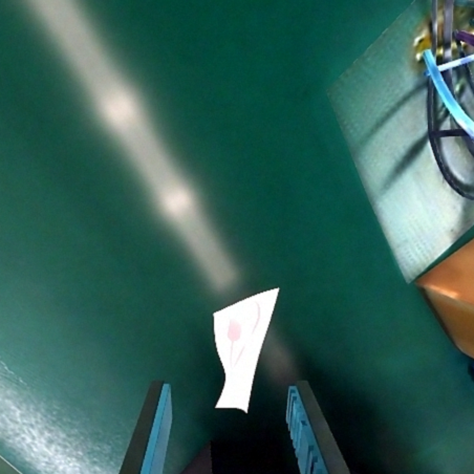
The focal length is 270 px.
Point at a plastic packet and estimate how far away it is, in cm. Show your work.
Location: (234, 334)
Endpoints: (215, 339), (259, 351)
Apparent size = √((259 - 215)² + (351 - 339)²) = 46 px
Physical size ≈ 3.5 cm
Depth = focal length × physical size / apparent size = 270 × 3.5 / 46 = 20.5 cm
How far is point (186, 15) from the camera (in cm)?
14.9
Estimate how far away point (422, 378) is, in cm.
23.6
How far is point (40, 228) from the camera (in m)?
0.173
